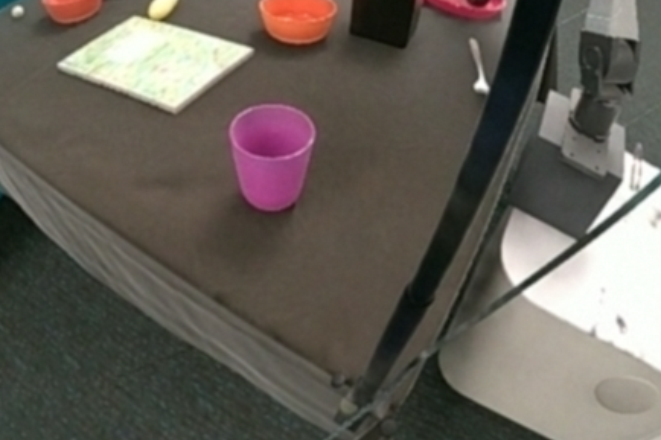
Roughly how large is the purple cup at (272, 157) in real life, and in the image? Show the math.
Actual span ~ 10.1 cm
Opposite edges: (272, 105), (272, 210)
Span in pixels = 210 - 105 = 105 px
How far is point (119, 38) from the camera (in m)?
0.679
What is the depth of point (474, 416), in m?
0.823
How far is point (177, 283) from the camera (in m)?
0.444
